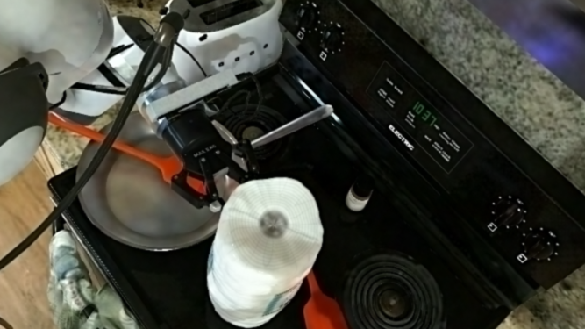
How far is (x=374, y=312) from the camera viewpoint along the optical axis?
3.268 feet

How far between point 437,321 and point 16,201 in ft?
5.260

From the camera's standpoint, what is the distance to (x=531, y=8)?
0.306 m

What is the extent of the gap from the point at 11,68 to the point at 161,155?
0.695 meters

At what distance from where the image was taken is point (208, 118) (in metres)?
0.832

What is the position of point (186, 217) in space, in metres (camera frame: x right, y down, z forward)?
(-0.203, 0.101, 1.028)

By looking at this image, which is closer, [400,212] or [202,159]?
[202,159]

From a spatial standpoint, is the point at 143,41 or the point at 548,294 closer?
the point at 143,41

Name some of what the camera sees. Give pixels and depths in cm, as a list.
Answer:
- stove coil (402, 322): 98.2 cm

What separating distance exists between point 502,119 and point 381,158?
293 mm

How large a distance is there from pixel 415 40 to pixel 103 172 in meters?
0.646

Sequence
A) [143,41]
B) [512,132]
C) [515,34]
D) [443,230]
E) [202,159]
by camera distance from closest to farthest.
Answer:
1. [515,34]
2. [143,41]
3. [202,159]
4. [512,132]
5. [443,230]

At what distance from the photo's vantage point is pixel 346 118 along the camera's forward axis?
3.848 feet

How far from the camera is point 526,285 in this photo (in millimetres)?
977

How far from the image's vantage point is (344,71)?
3.482ft

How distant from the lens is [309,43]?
110.3cm

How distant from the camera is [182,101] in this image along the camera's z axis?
747mm

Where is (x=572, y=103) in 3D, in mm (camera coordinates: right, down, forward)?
(427, -92, 794)
